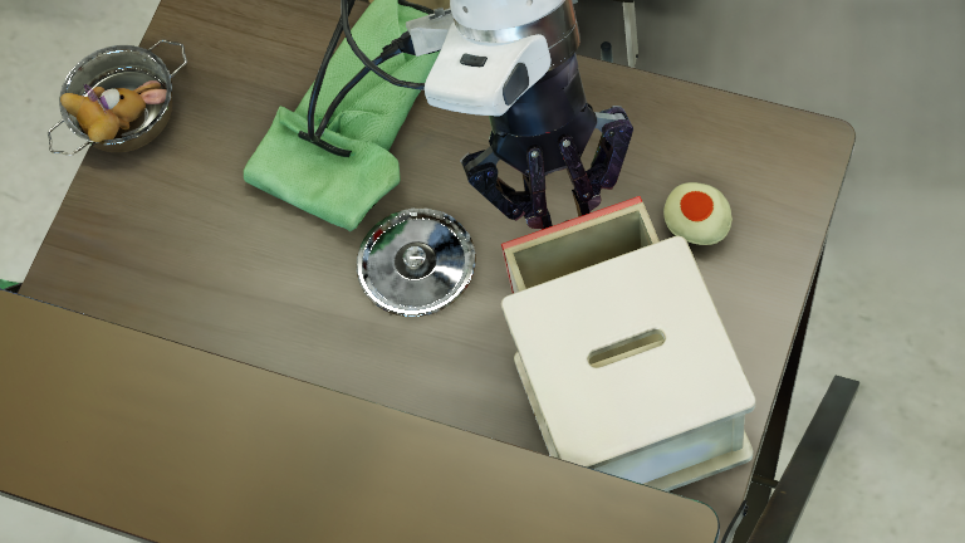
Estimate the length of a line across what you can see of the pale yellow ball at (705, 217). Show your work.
Real size ≈ 5.7 cm
Edge pixels: (667, 197), (729, 229)
Size in the image = √((729 - 667)² + (229 - 197)²) = 70 px
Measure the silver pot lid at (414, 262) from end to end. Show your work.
Real size ≈ 9.9 cm
Edge pixels: (357, 274), (474, 250)
Size in the image = √((474 - 357)² + (274 - 250)²) = 119 px
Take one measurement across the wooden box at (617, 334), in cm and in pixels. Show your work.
Real size ≈ 22.2 cm
Edge pixels: (575, 217), (674, 488)
Size in the image = √((674 - 575)² + (488 - 217)²) = 289 px
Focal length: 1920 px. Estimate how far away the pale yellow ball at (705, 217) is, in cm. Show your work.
Depth = focal length · real size / size in the image = 1920 · 5.7 / 70 = 156.3 cm
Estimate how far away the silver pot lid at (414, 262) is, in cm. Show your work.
Depth = focal length · real size / size in the image = 1920 · 9.9 / 119 = 159.7 cm
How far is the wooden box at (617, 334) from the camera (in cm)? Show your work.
Depth = focal length · real size / size in the image = 1920 · 22.2 / 289 = 147.5 cm
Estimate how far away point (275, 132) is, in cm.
162.7
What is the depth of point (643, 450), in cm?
139.0
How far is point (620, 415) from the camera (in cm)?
139.5
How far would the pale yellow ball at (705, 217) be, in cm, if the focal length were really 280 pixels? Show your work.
Depth = focal length · real size / size in the image = 280 · 5.7 / 70 = 22.8 cm
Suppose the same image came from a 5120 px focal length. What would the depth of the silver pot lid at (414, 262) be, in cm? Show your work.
Depth = focal length · real size / size in the image = 5120 · 9.9 / 119 = 425.9 cm
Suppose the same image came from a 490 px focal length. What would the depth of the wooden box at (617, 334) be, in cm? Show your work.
Depth = focal length · real size / size in the image = 490 · 22.2 / 289 = 37.6 cm
